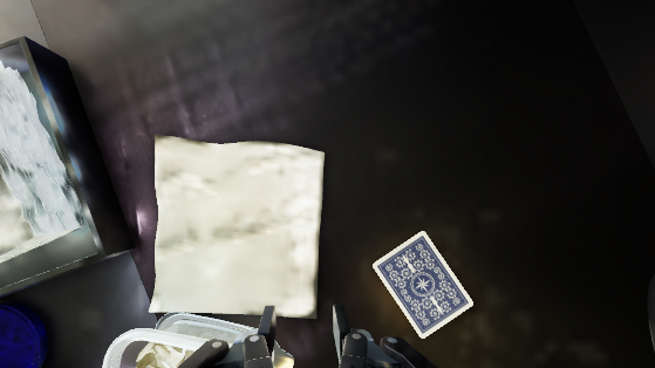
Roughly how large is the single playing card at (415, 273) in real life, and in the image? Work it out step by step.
True span ~ 8.8 cm
Edges: (397, 247), (448, 322)
Span in pixels = sqrt((448 - 397)**2 + (322 - 247)**2) = 91 px
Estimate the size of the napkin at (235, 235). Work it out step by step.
True span ~ 17.4 cm
Edges: (232, 314), (239, 141)
Span in pixels = sqrt((239 - 232)**2 + (314 - 141)**2) = 173 px
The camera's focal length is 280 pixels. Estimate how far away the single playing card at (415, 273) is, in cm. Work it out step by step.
Distance = focal length * true span / span in pixels = 280 * 8.8 / 91 = 27.1 cm
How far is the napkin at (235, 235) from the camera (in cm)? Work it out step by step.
Distance = focal length * true span / span in pixels = 280 * 17.4 / 173 = 28.2 cm
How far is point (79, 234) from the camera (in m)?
0.284
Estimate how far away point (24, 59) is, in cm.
27.3
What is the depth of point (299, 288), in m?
0.283
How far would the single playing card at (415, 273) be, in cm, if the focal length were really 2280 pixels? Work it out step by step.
Distance = focal length * true span / span in pixels = 2280 * 8.8 / 91 = 220.5 cm
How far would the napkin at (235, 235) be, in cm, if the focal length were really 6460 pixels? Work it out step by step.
Distance = focal length * true span / span in pixels = 6460 * 17.4 / 173 = 649.7 cm
